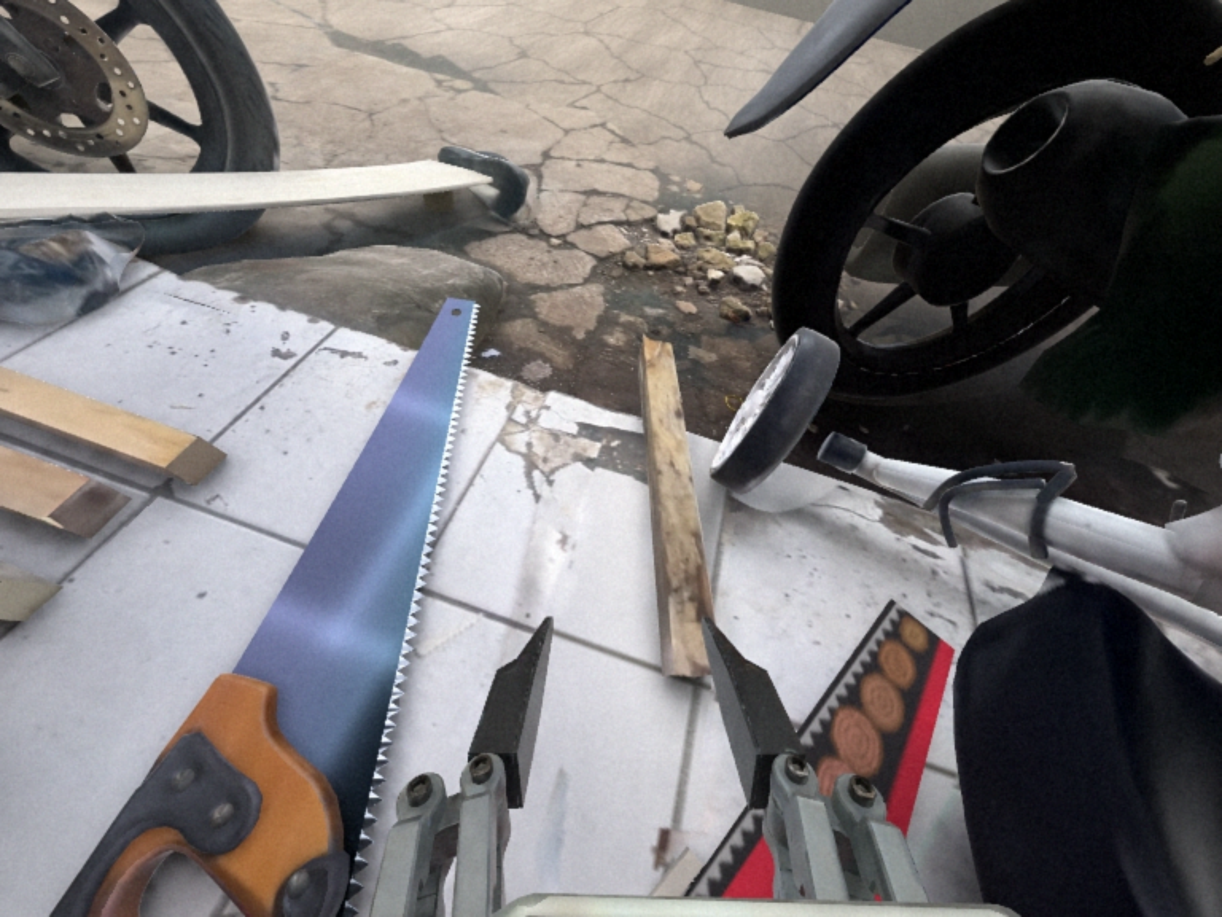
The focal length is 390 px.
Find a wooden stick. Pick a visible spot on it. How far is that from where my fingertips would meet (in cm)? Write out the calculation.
Where the fingertips would meet: at (627, 620), depth ≈ 15.9 cm
Wooden stick: at (19, 487), depth ≈ 24.2 cm
Forward = object depth - fingertip depth = 24.2 - 15.9 = 8.3 cm
Right of the fingertips ≈ -37.4 cm
Down from the fingertips ≈ -4.7 cm
Straight-line distance = √(forward² + right² + down²) = √(8.3² + (-37.4)² + (-4.7)²) = 38.6 cm
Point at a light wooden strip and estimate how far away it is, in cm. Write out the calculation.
Position in the image: (72, 416)
Edge pixels: (99, 451), (115, 406)
Apparent size = √((115 - 99)² + (451 - 406)²) = 48 px
Real size ≈ 3.5 cm
Distance = focal length · real size / apparent size = 390 · 3.5 / 48 = 28.4 cm
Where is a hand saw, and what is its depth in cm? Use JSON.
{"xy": [279, 822], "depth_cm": 18.5}
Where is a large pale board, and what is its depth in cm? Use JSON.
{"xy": [166, 198], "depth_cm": 47.0}
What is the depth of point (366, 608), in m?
0.25
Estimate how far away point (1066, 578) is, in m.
0.16
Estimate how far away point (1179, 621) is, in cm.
24.3
